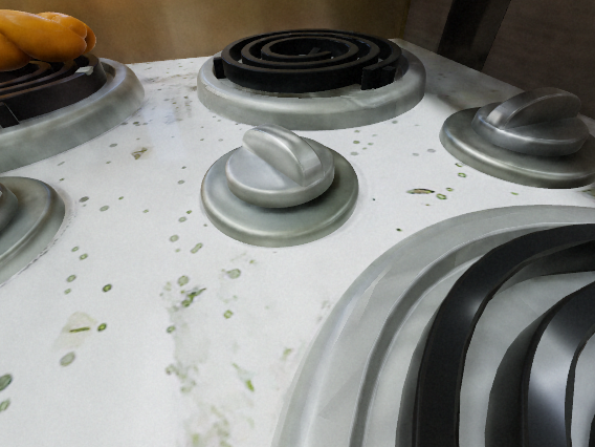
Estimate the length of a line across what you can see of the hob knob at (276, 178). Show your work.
Physical size ≈ 2.2 cm
Edge pixels: (265, 206), (295, 134)
Size in the image = √((295 − 265)² + (206 − 134)²) = 78 px
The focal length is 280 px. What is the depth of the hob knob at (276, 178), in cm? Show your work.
Depth = focal length × physical size ÷ size in the image = 280 × 2.2 ÷ 78 = 7.9 cm
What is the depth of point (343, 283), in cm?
6.7
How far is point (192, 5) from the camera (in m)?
0.20
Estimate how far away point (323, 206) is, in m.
0.08
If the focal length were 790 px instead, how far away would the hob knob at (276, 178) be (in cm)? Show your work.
Depth = focal length × physical size ÷ size in the image = 790 × 2.2 ÷ 78 = 22.3 cm
